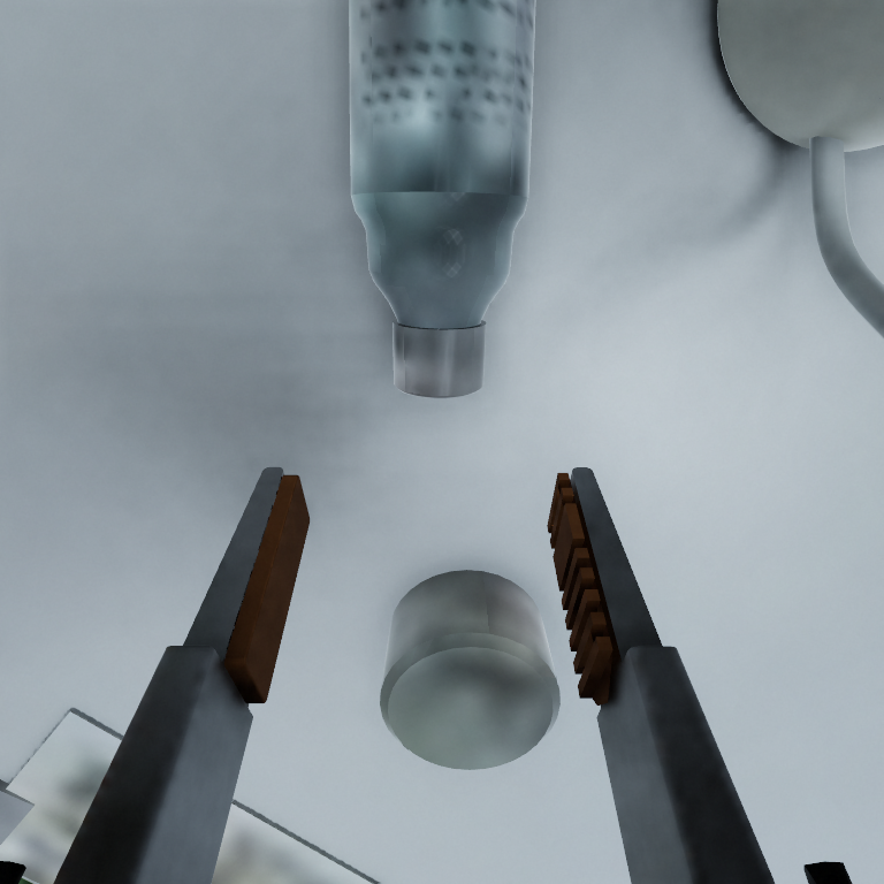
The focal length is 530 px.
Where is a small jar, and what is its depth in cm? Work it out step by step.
Position in the image: (477, 676)
Opposite edges: (438, 574), (487, 768)
Size in pixels = √((487 - 438)² + (768 - 574)²) = 200 px
True size ≈ 6.7 cm
Distance from the camera = focal length × true size / size in pixels = 530 × 6.7 / 200 = 17.8 cm
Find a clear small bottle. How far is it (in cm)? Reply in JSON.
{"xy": [446, 92], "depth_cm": 10.9}
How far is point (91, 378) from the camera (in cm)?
17.5
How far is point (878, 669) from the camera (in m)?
0.218
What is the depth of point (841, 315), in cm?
16.6
